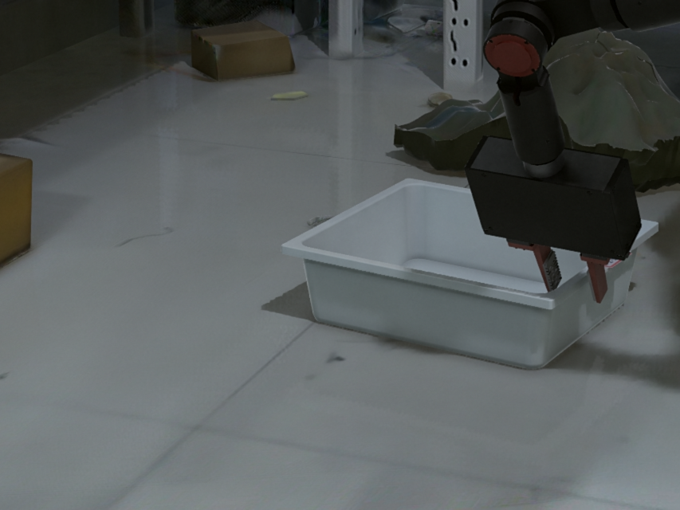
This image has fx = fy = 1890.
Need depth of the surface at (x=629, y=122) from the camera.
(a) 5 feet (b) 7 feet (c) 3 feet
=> (b) 7 feet
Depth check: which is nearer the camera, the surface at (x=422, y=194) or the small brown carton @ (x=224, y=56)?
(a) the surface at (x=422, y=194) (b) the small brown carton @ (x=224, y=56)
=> (a) the surface at (x=422, y=194)
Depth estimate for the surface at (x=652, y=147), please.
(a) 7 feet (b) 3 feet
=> (a) 7 feet
